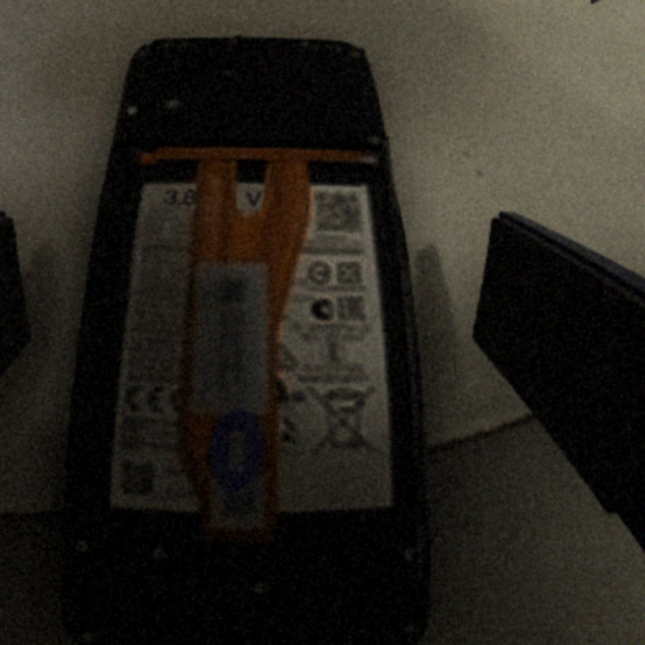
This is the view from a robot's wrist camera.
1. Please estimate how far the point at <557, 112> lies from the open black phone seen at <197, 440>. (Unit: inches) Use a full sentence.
The distance separating the point at <557, 112> and the open black phone seen at <197, 440> is roughly 6.1 inches.
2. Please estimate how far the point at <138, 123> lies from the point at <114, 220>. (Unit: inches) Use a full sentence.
The distance separating the point at <138, 123> and the point at <114, 220> is roughly 1.1 inches.
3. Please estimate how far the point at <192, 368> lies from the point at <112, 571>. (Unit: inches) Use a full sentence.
The distance separating the point at <192, 368> and the point at <112, 571> is roughly 1.7 inches.
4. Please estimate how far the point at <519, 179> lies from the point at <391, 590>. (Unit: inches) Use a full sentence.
The distance separating the point at <519, 179> and the point at <391, 590> is roughly 4.5 inches.
